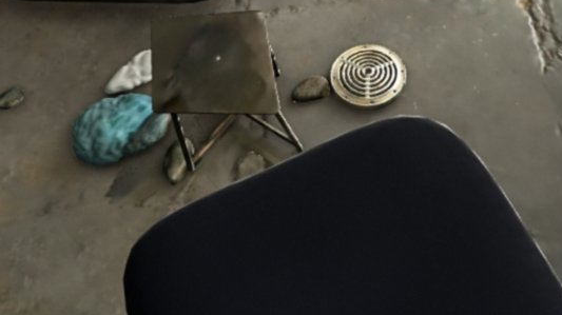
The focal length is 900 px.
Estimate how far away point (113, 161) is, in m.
1.68
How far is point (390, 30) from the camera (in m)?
1.82
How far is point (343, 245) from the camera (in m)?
1.04
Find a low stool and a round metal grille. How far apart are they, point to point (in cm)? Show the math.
Low stool: pixel (211, 73), depth ≈ 157.3 cm
Round metal grille: pixel (381, 103), depth ≈ 170.3 cm
Offset across the image ≈ 30.8 cm
Depth offset = 170.3 − 157.3 = 13.0 cm
Straight-line distance = √(offset across the image² + depth offset²) = √(30.8² + 13.0²) = 33.4 cm
